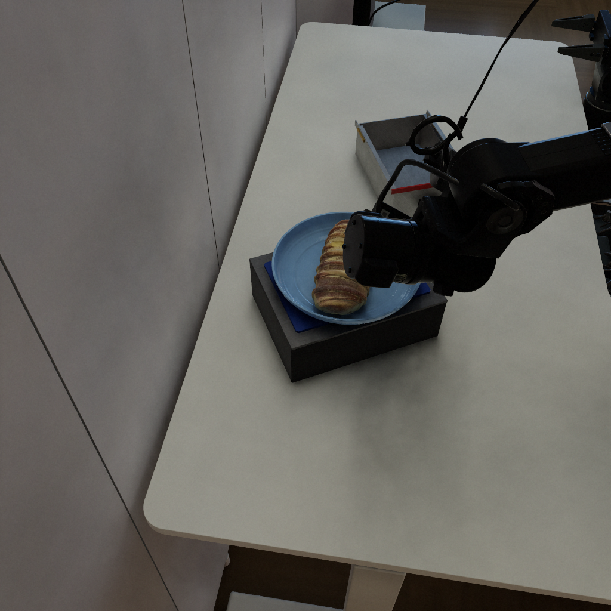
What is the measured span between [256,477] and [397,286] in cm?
29.8

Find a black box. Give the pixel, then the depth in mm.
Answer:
[370, 338], 827 mm

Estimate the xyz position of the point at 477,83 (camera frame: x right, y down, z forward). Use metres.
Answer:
(0.349, -0.452, 1.310)

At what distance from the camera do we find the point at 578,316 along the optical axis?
91.4cm

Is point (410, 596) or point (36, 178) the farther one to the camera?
point (410, 596)

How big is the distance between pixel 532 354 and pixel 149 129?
0.57 metres

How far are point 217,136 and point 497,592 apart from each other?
112.6cm

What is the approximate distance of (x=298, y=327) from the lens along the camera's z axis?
0.80 meters

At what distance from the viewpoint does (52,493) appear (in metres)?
0.54

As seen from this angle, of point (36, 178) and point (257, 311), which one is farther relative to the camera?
point (257, 311)

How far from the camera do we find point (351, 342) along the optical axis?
81.8cm

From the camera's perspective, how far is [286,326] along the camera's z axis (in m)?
0.80

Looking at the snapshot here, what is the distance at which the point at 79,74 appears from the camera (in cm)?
48.3

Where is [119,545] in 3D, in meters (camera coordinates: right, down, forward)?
(-0.206, 0.265, 0.713)

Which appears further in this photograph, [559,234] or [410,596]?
[410,596]

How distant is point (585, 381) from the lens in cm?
84.3

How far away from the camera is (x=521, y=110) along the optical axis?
1.25 meters

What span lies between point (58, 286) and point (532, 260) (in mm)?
730
